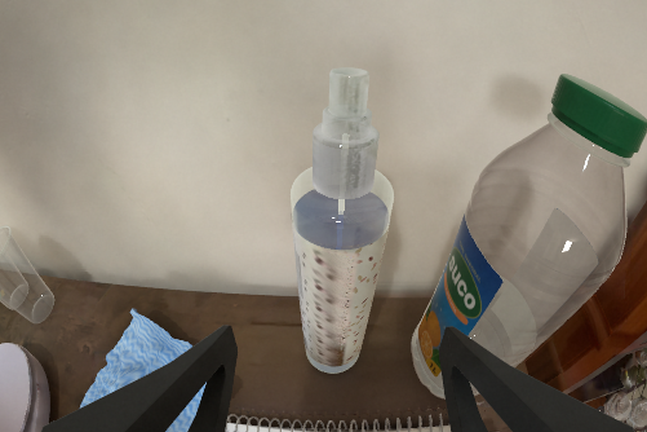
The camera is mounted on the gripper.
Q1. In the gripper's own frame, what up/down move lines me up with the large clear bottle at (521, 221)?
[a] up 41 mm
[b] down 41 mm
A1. [a] up 41 mm

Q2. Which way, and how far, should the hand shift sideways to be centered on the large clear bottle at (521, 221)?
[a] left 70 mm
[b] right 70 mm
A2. [b] right 70 mm

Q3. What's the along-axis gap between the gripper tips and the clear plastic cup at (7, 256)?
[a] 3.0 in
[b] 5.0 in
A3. [a] 3.0 in

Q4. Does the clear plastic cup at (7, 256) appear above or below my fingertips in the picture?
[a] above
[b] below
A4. [a] above

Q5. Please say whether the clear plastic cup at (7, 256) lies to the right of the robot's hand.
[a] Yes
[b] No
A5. [b] No

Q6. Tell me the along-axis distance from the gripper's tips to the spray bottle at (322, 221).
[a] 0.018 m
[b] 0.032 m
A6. [b] 0.032 m

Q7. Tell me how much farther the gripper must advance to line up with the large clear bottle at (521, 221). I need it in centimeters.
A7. 1.7 cm

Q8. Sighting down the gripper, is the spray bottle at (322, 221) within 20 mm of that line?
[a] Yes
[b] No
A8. [b] No

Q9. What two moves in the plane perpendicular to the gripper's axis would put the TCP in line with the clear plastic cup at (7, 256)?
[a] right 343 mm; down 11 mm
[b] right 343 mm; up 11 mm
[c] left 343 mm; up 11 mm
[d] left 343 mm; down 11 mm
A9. [d] left 343 mm; down 11 mm

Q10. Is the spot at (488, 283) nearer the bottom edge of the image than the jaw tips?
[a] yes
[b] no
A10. [b] no

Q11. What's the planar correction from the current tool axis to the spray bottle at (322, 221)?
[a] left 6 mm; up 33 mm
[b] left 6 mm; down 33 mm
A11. [a] left 6 mm; up 33 mm

